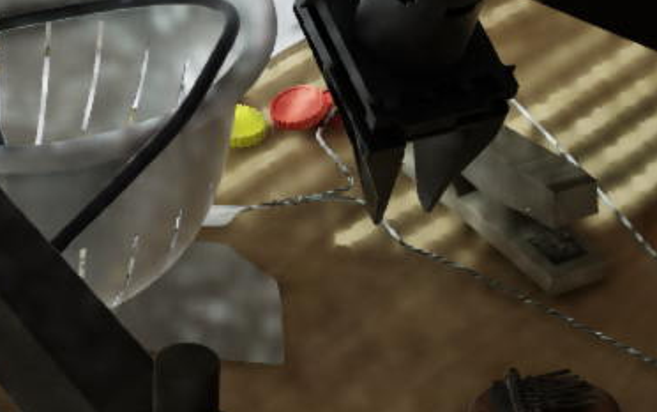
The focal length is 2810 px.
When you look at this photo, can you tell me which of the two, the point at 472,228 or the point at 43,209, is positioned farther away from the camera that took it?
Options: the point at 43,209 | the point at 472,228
the point at 472,228
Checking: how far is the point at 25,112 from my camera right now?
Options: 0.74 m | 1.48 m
1.48 m
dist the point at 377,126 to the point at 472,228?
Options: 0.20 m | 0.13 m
0.13 m
